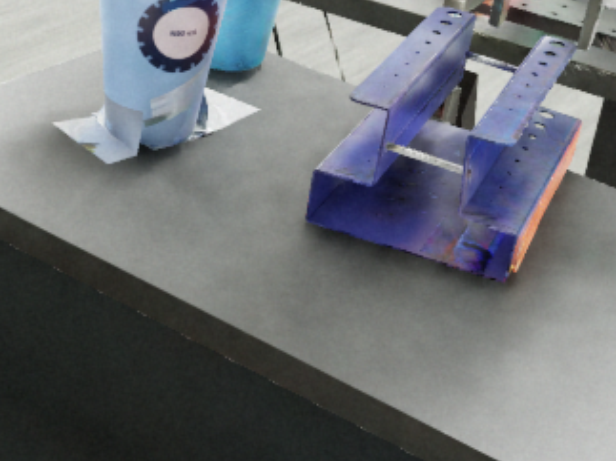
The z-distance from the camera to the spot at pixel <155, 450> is 30.8 in.
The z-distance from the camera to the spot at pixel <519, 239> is 30.6 in.
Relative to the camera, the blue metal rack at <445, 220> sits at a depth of 32.9 in.
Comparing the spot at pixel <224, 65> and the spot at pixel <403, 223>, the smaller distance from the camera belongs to the spot at pixel <403, 223>.
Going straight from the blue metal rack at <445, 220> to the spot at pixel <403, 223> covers 1.1 in.
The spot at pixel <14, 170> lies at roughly 32.1 in from the camera.
